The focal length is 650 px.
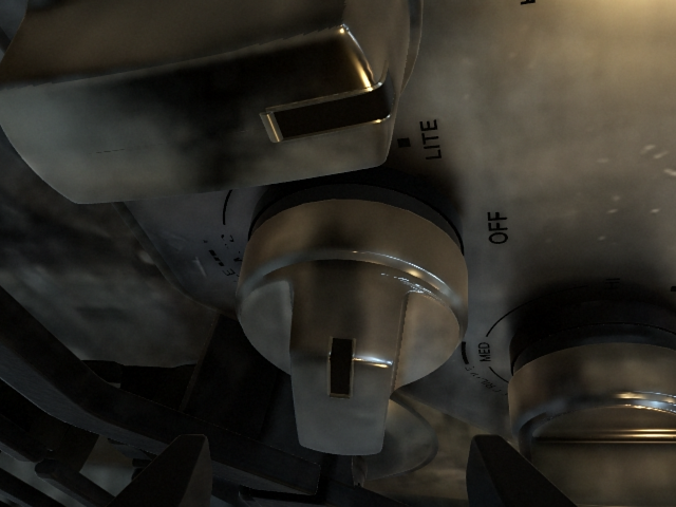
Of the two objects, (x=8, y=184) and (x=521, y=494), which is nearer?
(x=521, y=494)

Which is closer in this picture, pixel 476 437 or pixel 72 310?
pixel 476 437

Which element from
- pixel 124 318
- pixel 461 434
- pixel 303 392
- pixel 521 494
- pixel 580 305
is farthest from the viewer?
pixel 461 434

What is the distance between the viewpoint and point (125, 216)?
0.13 meters

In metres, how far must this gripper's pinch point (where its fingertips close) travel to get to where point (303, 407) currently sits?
0.01

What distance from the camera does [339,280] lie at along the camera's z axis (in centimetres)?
10.1

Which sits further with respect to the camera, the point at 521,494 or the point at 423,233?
the point at 423,233

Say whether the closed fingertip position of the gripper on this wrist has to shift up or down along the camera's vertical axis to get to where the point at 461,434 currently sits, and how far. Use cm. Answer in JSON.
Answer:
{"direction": "down", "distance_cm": 5.0}

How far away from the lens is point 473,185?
11.7 centimetres

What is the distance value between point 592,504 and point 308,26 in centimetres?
11.6

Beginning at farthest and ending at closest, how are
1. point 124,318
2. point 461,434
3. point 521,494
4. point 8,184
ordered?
1. point 461,434
2. point 124,318
3. point 8,184
4. point 521,494

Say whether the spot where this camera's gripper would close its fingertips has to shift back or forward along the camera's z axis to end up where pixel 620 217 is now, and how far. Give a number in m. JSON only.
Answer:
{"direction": "forward", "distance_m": 0.022}

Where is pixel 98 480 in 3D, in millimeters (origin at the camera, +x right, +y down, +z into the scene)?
(-155, 147, 422)

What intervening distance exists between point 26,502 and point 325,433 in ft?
0.59

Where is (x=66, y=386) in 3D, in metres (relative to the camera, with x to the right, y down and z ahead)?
(-0.059, 0.029, 0.140)

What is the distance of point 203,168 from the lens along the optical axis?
0.06 metres

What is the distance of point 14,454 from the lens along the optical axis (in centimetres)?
18.9

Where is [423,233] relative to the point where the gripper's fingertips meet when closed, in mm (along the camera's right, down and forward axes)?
(14, -33, 11)

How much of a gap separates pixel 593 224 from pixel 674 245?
17mm

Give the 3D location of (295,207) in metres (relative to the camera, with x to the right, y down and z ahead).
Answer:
(-0.007, -0.008, 0.112)

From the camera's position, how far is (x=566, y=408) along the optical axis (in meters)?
0.13

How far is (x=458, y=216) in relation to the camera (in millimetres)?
124

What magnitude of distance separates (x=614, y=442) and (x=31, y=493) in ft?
0.68

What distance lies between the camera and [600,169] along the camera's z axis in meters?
0.11

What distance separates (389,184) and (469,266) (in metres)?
0.03

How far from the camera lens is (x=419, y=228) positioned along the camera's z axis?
10.9cm

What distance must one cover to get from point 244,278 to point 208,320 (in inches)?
5.24
